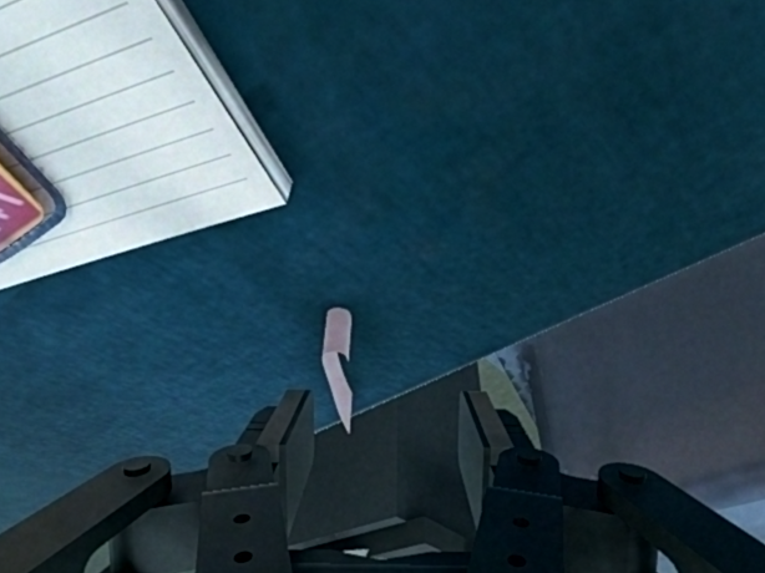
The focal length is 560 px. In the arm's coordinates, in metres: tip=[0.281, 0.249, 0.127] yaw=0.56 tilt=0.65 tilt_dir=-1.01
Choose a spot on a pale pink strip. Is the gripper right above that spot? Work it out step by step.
Pale pink strip: at (333, 369)
Where the gripper would land: (388, 272)
Offset right in the image ~ -0.021 m
Offset up in the image ~ -0.043 m
Image right, in the arm's axes = (cos(yaw), sin(yaw)) = (cos(0.56), sin(0.56)) = (0.847, 0.531)
Image up, in the arm's axes = (-sin(yaw), cos(yaw)) = (-0.531, 0.847)
Move = offset right * image right + offset up * image up = -0.021 * (0.847, 0.531) + (-0.043) * (-0.531, 0.847) = (0.005, -0.048) m
Target = tip + move = (0.281, 0.249) + (0.005, -0.048) = (0.286, 0.201) m
Length of the move = sqrt(0.005**2 + (-0.048)**2) = 0.048 m
Lined up (within 0.02 m)? 0.048 >= 0.02, so no
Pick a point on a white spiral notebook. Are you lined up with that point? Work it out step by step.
White spiral notebook: at (109, 150)
Where the gripper would land: (388, 272)
Offset right in the image ~ -0.075 m
Offset up in the image ~ 0.055 m
Image right, in the arm's axes = (cos(yaw), sin(yaw)) = (cos(0.56), sin(0.56)) = (0.847, 0.531)
Image up, in the arm's axes = (-sin(yaw), cos(yaw)) = (-0.531, 0.847)
Move = offset right * image right + offset up * image up = -0.075 * (0.847, 0.531) + 0.055 * (-0.531, 0.847) = (-0.093, 0.007) m
Target = tip + move = (0.281, 0.249) + (-0.093, 0.007) = (0.188, 0.256) m
Length of the move = sqrt((-0.093)**2 + 0.007**2) = 0.093 m
Lined up (within 0.02 m)? 0.093 >= 0.02, so no
